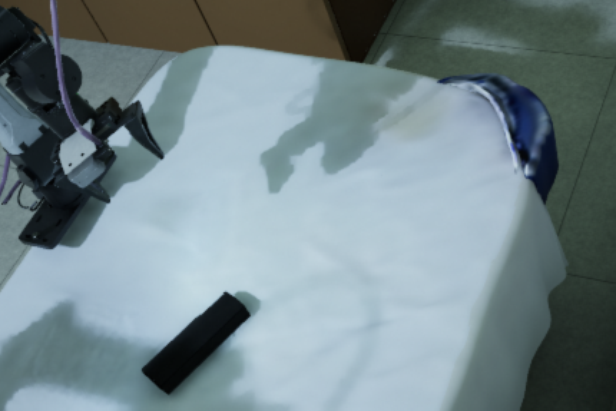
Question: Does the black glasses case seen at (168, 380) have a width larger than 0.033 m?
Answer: Yep.

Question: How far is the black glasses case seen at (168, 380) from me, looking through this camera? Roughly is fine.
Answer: 1.4 m.

